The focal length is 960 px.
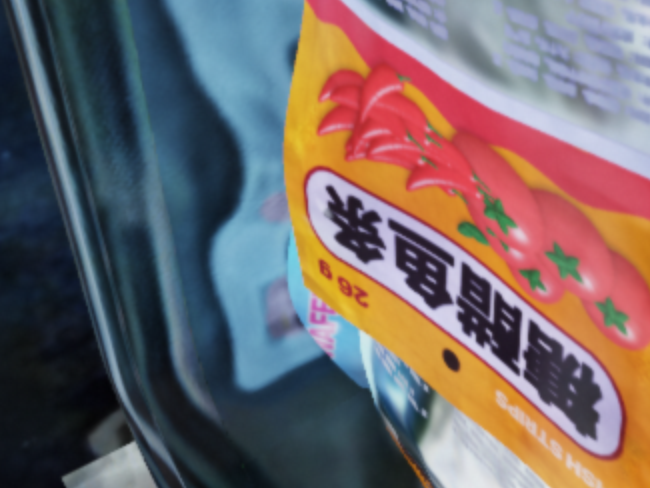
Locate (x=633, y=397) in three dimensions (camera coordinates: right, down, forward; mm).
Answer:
(66, 33, 203)

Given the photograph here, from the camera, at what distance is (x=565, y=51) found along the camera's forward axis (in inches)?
6.53

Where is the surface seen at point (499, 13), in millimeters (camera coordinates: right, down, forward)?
(32, -43, 174)

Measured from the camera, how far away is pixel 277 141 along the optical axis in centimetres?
31.2

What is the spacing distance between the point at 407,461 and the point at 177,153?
0.500ft

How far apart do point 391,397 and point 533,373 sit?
101 millimetres

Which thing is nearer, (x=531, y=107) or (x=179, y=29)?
(x=531, y=107)

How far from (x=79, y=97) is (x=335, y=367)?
6.05 inches

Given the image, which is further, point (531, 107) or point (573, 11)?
point (531, 107)

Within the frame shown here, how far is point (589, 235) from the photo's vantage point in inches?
7.48

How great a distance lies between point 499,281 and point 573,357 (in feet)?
0.087

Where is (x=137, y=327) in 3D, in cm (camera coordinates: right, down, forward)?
(-6.2, 2.7, 33.0)

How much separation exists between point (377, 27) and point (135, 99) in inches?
3.52

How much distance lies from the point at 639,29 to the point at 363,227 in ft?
0.428

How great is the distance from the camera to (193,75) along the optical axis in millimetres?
281

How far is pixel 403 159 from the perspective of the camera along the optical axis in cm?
24.2

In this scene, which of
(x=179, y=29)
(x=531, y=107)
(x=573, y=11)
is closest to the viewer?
(x=573, y=11)

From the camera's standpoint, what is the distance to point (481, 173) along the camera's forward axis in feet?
0.689

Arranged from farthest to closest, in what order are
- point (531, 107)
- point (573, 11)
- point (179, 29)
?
point (179, 29) → point (531, 107) → point (573, 11)

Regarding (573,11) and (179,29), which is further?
(179,29)

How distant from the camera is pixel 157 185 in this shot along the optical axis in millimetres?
299

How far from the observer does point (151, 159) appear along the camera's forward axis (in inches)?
11.52

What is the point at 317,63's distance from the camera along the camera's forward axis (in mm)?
261
